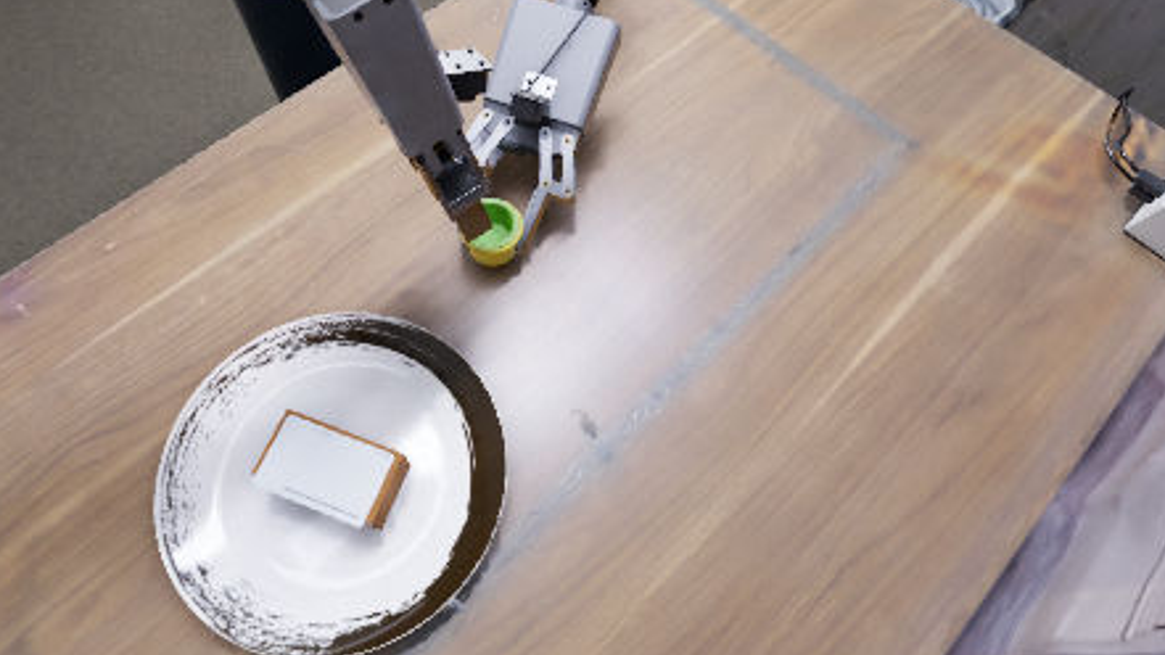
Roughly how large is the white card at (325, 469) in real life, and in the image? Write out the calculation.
Physical span ≈ 8.6 cm
Opposite edges: (269, 447), (377, 491)
Span in pixels = sqrt((377 - 269)^2 + (491 - 447)^2) = 117 px
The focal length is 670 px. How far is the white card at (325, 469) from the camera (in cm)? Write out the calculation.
Distance from the camera = focal length * physical span / span in pixels = 670 * 8.6 / 117 = 49.2 cm
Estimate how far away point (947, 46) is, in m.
0.734
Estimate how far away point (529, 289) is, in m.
0.596
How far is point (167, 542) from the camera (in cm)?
48.4
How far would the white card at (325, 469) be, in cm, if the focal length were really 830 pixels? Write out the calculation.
Distance from the camera = focal length * physical span / span in pixels = 830 * 8.6 / 117 = 61.0 cm
